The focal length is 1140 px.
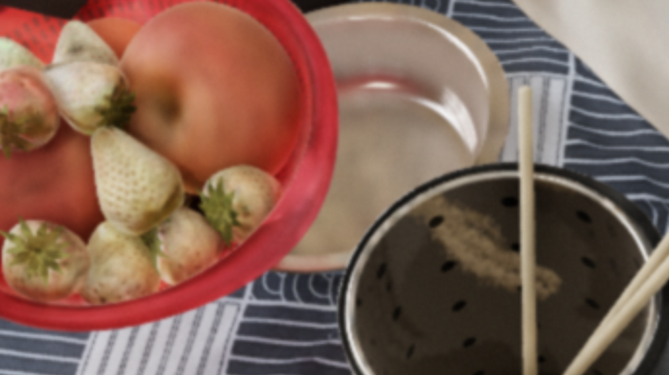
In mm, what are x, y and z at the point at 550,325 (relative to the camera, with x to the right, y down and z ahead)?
(89, 57, 467)

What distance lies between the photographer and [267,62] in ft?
1.496

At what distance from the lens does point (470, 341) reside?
0.472 m

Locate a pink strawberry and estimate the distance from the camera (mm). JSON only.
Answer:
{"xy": [2, 116], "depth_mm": 430}

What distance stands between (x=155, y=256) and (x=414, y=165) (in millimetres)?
205

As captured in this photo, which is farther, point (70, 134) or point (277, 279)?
point (277, 279)

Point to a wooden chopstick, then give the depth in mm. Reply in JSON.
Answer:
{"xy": [526, 271], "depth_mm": 401}

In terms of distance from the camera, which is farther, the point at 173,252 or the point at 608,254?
the point at 173,252

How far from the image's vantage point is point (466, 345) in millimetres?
473

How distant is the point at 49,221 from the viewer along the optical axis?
1.474 ft

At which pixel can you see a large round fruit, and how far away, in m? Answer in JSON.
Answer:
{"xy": [219, 120], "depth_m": 0.443}

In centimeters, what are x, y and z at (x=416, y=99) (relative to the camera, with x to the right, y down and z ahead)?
(4.6, -4.9, 64.0)

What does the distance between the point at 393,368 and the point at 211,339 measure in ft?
0.556

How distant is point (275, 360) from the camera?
56.0 cm

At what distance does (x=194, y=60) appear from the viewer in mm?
443

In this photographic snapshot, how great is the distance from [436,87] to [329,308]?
0.469 ft

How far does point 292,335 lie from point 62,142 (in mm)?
168

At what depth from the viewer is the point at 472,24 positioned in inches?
26.38

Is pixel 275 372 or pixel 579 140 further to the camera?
pixel 579 140

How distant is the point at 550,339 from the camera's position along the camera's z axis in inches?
18.74
